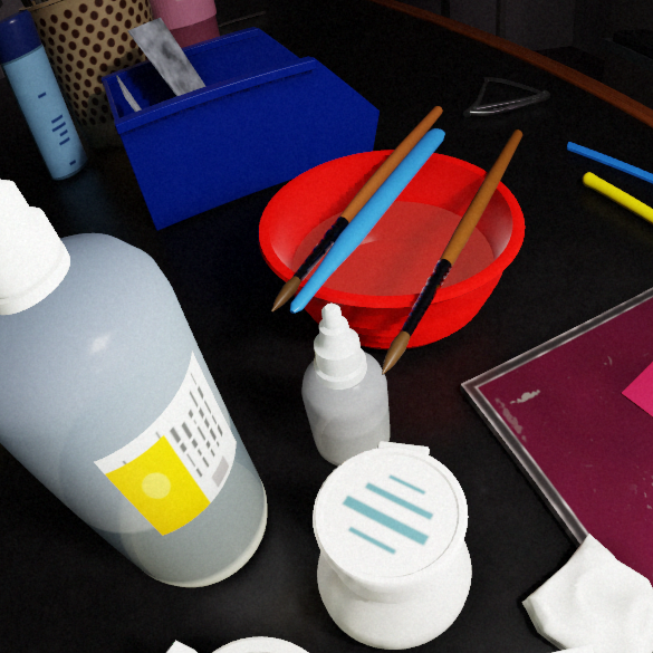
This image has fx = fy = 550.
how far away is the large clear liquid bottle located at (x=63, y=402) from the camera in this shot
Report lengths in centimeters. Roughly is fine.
about 10 cm
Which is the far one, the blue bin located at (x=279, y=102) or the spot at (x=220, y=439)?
the blue bin located at (x=279, y=102)
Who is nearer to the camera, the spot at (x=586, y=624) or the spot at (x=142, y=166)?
the spot at (x=586, y=624)
